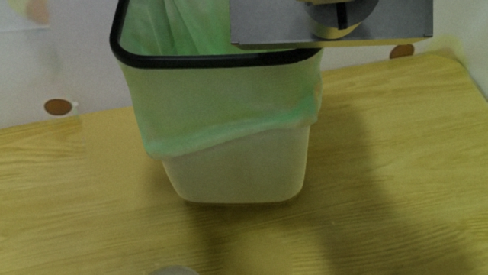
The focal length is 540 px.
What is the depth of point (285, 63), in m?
0.505
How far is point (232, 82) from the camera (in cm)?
52.8
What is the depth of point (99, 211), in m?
0.770
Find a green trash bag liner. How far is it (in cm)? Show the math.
Position in the image: (264, 100)
Edge pixels: (133, 108), (321, 100)
Size in pixels = sqrt((321 - 133)^2 + (108 - 100)^2) = 188 px
True size ≈ 19.9 cm
Depth = focal length * true size / size in pixels = 540 * 19.9 / 188 = 57.2 cm
